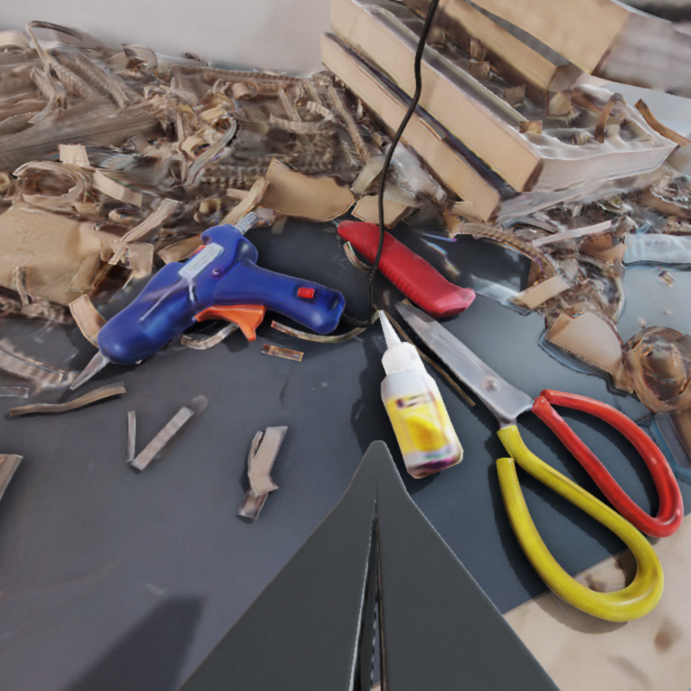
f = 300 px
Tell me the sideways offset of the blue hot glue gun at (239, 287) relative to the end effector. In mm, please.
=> 87 millimeters to the left
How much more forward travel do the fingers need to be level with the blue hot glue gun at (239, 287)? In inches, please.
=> 4.1 inches
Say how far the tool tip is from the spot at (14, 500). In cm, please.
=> 17.1 centimeters
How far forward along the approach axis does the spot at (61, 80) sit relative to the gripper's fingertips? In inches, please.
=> 9.8 inches
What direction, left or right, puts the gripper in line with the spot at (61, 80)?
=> left
